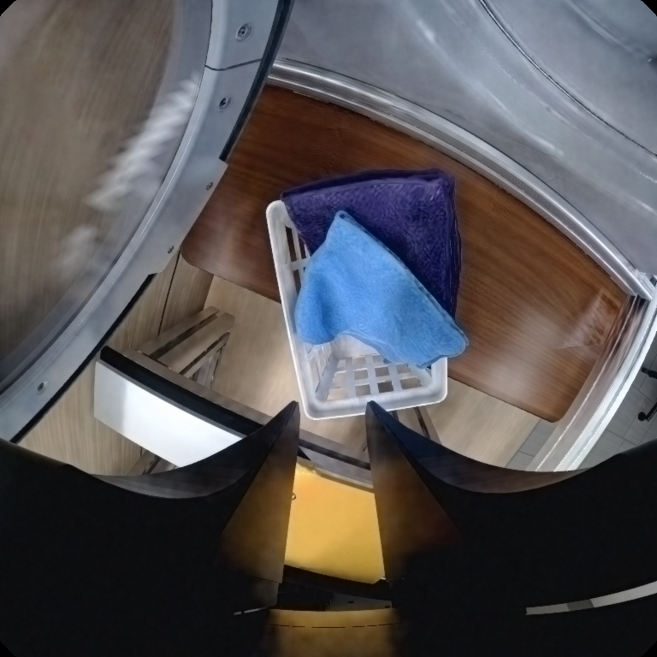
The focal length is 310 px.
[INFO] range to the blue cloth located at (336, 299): 19.7 cm
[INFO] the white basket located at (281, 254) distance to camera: 19.2 cm
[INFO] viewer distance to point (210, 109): 9.1 cm
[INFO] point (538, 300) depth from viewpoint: 24.3 cm
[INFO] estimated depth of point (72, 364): 11.4 cm
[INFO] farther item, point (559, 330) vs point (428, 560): Point (559, 330)
